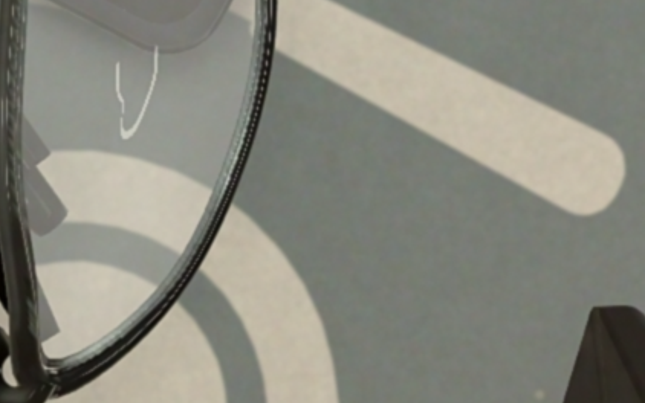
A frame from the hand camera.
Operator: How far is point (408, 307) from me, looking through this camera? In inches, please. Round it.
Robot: 9 inches
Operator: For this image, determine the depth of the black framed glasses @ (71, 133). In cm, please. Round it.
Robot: 16 centimetres
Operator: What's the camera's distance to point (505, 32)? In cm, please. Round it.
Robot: 23 centimetres
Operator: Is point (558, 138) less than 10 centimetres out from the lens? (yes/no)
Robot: no
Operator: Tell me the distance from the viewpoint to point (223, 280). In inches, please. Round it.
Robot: 9 inches
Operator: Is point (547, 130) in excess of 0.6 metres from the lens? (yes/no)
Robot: no
